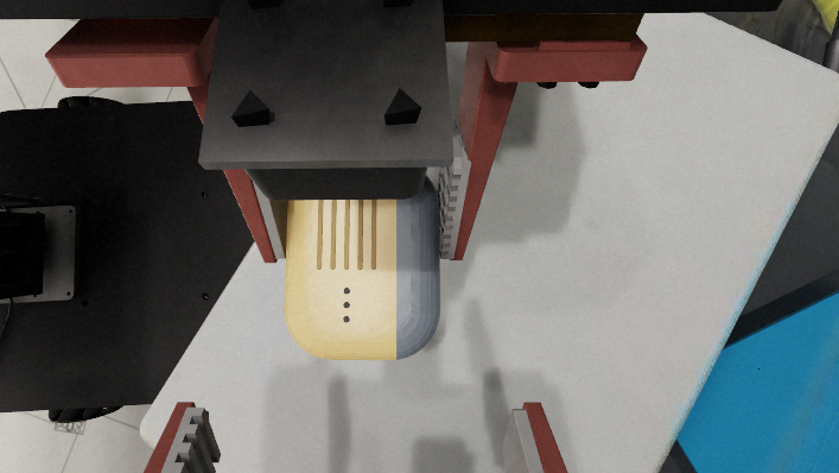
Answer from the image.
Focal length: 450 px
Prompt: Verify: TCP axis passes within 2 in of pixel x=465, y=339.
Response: No

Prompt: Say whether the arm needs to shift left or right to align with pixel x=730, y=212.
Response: Right

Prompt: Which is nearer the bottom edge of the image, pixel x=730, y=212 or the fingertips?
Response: The fingertips

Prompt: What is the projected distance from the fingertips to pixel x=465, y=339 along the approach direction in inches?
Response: 4.1 in

